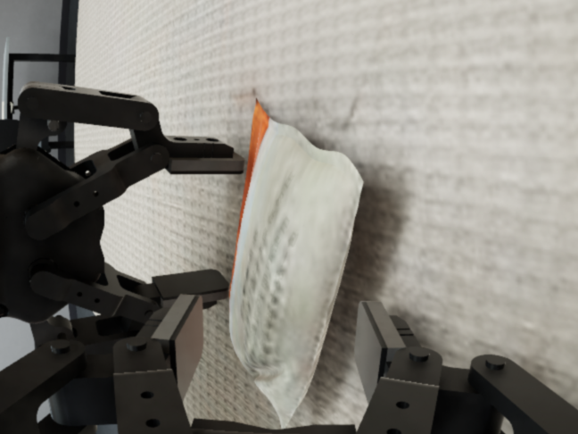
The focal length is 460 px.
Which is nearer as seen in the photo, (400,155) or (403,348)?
(403,348)

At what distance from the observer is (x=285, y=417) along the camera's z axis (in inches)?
7.10

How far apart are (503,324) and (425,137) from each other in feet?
0.204

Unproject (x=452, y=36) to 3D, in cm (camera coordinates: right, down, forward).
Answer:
(5.0, -5.4, 12.8)

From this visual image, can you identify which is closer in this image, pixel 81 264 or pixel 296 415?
pixel 81 264

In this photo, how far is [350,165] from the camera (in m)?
0.139

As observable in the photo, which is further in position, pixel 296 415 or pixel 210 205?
pixel 210 205

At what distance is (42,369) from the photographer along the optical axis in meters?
0.090

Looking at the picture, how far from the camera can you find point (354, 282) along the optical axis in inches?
6.85

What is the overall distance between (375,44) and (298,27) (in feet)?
0.153

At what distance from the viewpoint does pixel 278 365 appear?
0.568 feet

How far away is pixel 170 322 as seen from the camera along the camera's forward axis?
0.407 feet

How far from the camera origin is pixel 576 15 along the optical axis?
9.6 centimetres

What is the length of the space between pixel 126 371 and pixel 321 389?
0.395ft

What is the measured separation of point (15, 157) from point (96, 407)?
0.113m

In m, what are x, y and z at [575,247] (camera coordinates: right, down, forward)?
(0.074, 0.008, 0.104)

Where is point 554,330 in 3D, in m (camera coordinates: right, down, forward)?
(0.072, 0.031, 0.110)

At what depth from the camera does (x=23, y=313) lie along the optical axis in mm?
186

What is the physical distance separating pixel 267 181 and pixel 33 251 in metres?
0.105

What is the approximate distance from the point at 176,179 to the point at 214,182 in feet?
0.185

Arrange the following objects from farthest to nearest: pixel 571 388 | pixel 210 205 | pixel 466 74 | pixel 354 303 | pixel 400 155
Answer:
pixel 210 205 > pixel 354 303 > pixel 400 155 > pixel 466 74 > pixel 571 388

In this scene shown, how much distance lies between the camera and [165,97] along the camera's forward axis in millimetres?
310

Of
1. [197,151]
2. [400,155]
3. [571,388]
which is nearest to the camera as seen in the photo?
[571,388]
